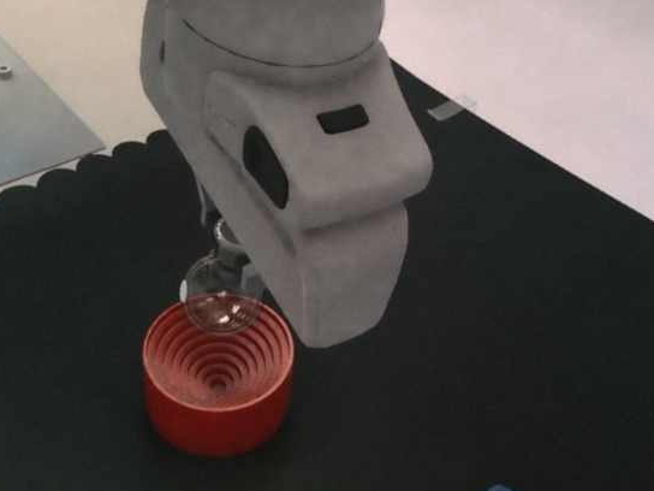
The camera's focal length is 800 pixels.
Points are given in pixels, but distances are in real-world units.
Going straight from the point at 160,343 to the point at 241,177 covers 18.9 centimeters.
Out of the point at 241,177 and the point at 519,202, closest to the camera is the point at 241,177.
The range from the camera to the point at 323,60 is 30.2 centimeters.
From where the picture was taken, the point at 90,123 is about 74.2 centimeters away.
From the lens, the point at 265,113 is about 30.1 centimeters away.
The point at 160,343 sits 52.0 centimeters from the camera.
As the crow flies, the point at 323,60 to the point at 519,202 is 46.3 centimeters.
